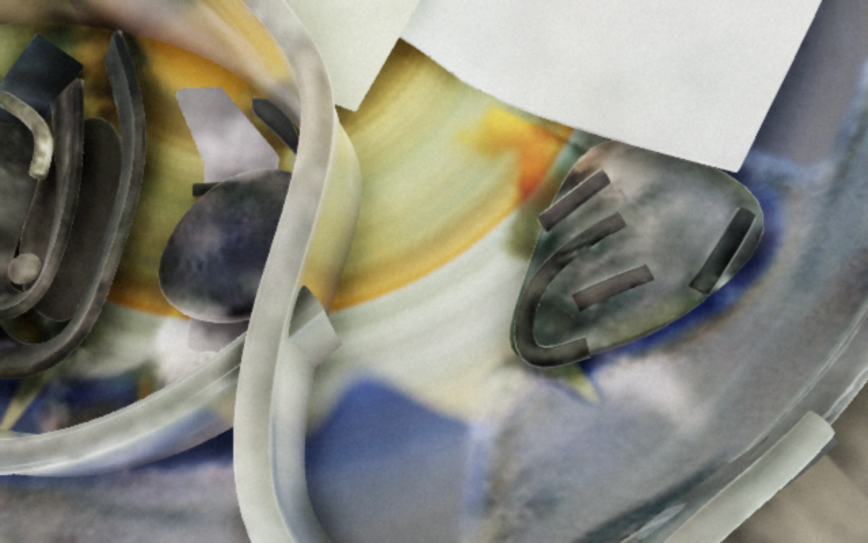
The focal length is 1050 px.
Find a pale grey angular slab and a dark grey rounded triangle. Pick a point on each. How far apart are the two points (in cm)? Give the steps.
Pale grey angular slab: at (217, 136), depth ≈ 21.4 cm
Dark grey rounded triangle: at (640, 228), depth ≈ 19.9 cm
Gap across the image ≈ 8.6 cm
Depth gap = 21.4 - 19.9 = 1.5 cm
Distance = sqrt(gap across the image^2 + depth gap^2) = sqrt(8.6^2 + 1.5^2) = 8.7 cm
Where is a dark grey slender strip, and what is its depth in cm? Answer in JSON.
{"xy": [266, 106], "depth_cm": 21.2}
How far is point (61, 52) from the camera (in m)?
0.214
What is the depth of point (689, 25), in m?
0.197
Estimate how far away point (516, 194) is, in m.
0.208
